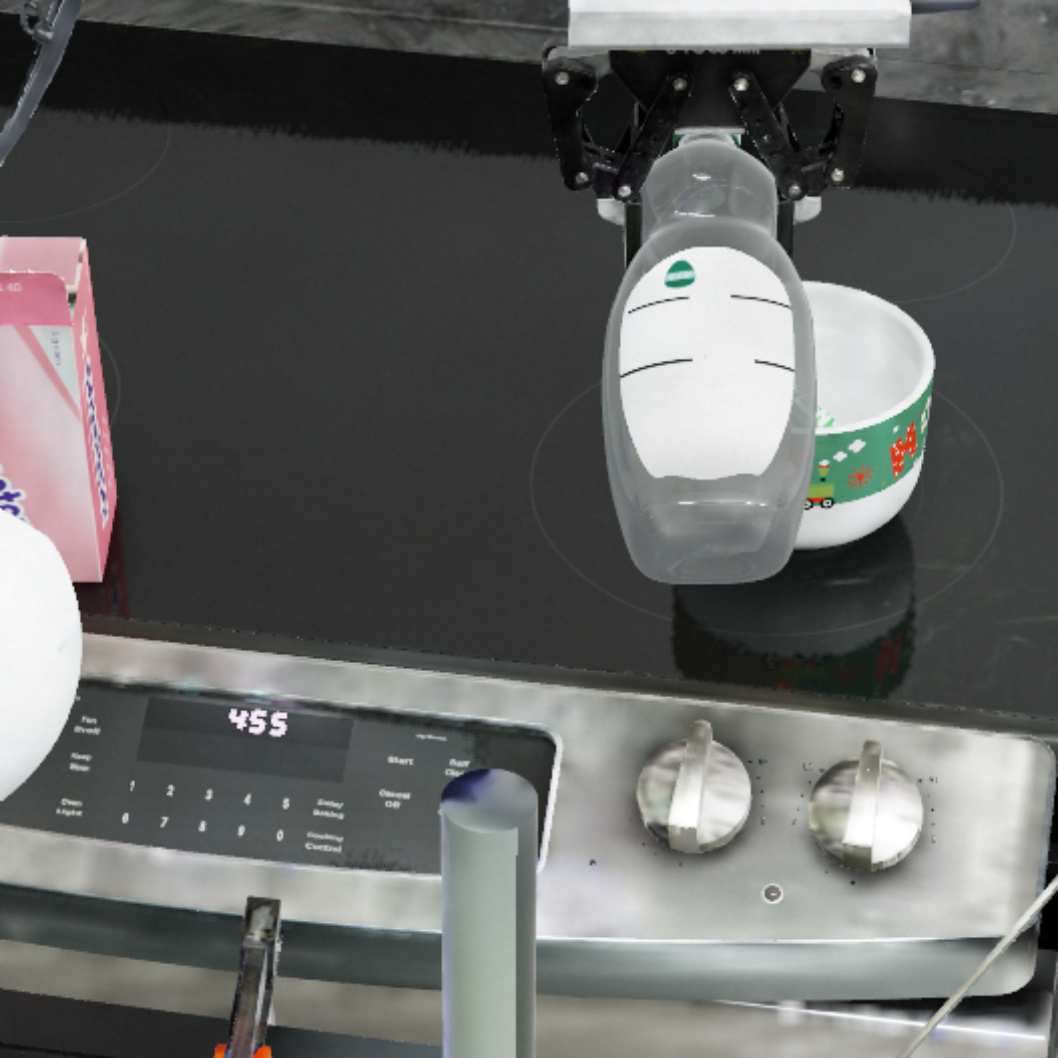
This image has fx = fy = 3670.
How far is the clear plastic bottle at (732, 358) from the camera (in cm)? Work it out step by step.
True size ≈ 8.9 cm
Edge pixels: (604, 358), (814, 358)
Apparent size = 814 − 604 = 210 px
Depth = focal length × true size / apparent size = 3670 × 8.9 / 210 = 155.5 cm
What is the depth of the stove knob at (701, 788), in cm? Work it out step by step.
True size ≈ 5.2 cm
Edge pixels: (650, 830), (738, 758)
Apparent size = √((738 − 650)² + (830 − 758)²) = 114 px
Depth = focal length × true size / apparent size = 3670 × 5.2 / 114 = 167.4 cm
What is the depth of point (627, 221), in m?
1.58
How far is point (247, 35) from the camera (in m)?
2.10
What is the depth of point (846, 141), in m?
1.55
